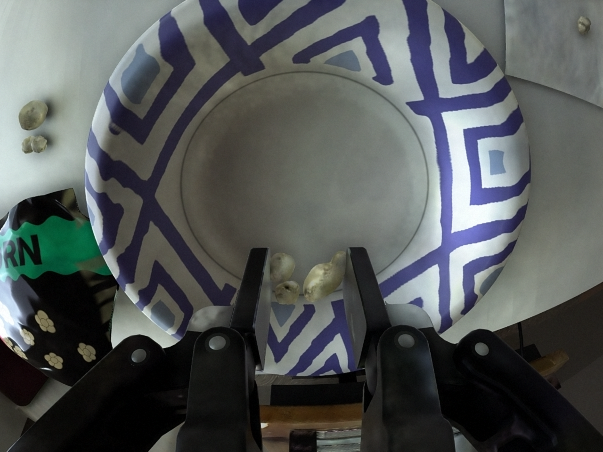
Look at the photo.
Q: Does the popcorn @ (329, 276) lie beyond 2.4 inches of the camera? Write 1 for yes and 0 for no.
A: 1
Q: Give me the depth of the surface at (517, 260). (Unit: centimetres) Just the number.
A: 12.8
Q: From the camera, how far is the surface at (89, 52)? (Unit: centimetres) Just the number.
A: 6.9
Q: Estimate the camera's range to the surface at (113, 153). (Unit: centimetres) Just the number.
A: 6.0
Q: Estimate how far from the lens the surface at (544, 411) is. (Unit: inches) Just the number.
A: 1.2
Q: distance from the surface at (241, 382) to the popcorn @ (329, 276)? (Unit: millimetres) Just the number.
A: 52
